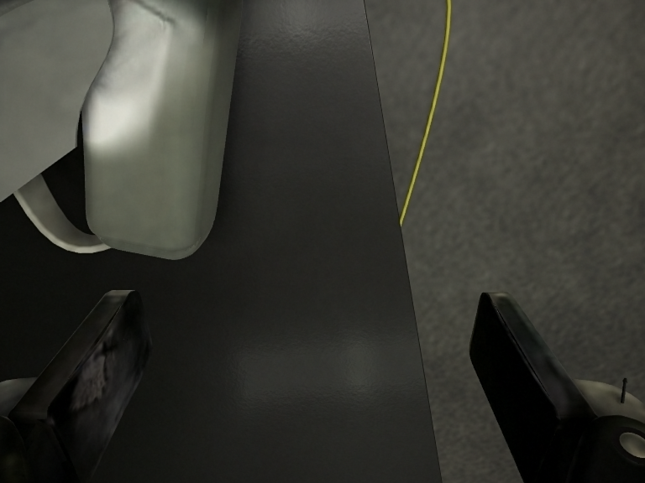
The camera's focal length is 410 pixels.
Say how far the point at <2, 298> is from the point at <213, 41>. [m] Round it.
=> 0.30
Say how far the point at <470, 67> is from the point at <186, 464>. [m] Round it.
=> 1.02
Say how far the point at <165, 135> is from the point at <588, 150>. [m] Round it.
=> 1.18
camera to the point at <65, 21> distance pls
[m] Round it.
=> 0.18
